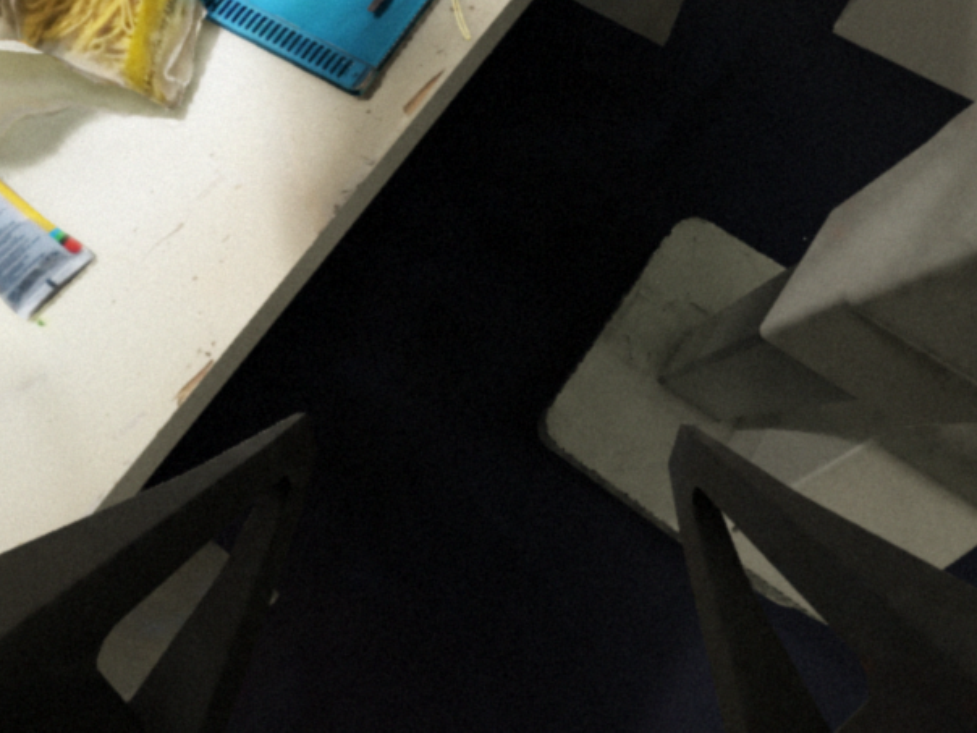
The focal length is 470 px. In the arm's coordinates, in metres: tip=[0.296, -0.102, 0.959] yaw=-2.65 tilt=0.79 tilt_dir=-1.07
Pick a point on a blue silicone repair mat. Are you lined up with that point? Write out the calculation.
Blue silicone repair mat: at (293, 16)
Where the gripper would land if lowered vertically: (498, 449)
Error right in the image ~ -0.166 m
Error up in the image ~ 0.304 m
Image right, in the arm's axes = (cos(yaw), sin(yaw)) = (cos(-2.65), sin(-2.65)) = (-0.882, -0.472)
Image up, in the arm's axes = (-sin(yaw), cos(yaw)) = (0.472, -0.882)
Move = error right * image right + error up * image up = -0.166 * (-0.882, -0.472) + 0.304 * (0.472, -0.882) = (0.290, -0.190) m
Goal = tip + move = (0.296, -0.102) + (0.290, -0.190) = (0.586, -0.292) m
Distance to move = sqrt(0.290**2 + (-0.190)**2) = 0.347 m
Lined up (within 0.02 m)? 0.347 >= 0.02, so no
